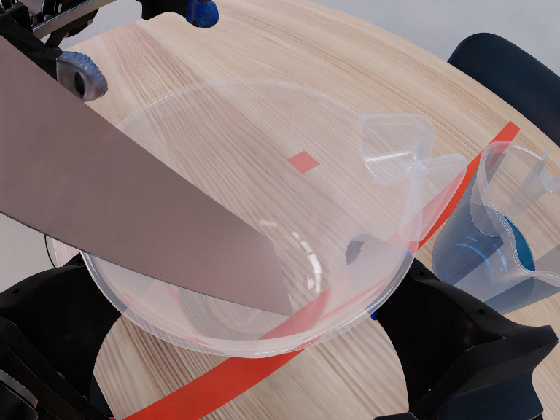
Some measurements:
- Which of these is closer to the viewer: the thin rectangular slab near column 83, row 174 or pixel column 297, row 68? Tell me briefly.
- Closer: the thin rectangular slab near column 83, row 174
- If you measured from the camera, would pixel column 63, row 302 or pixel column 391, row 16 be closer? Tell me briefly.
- Pixel column 63, row 302, by the look of it.
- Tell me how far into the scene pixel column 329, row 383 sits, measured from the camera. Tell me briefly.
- Close to 13.7 centimeters.
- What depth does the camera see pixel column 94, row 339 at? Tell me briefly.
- I'd say 8.0 centimeters.
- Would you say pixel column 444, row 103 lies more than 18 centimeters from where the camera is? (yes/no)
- Yes.
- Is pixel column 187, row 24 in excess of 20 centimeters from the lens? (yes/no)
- Yes.
